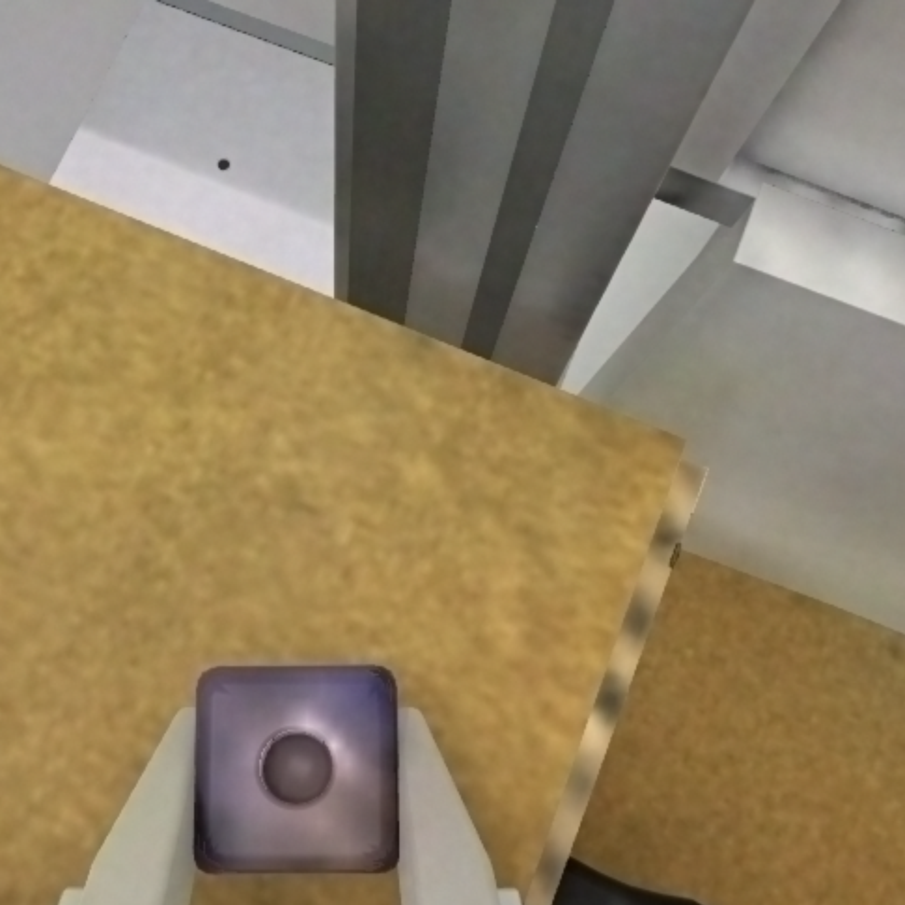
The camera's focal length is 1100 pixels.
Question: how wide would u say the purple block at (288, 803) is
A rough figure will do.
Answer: 3 centimeters

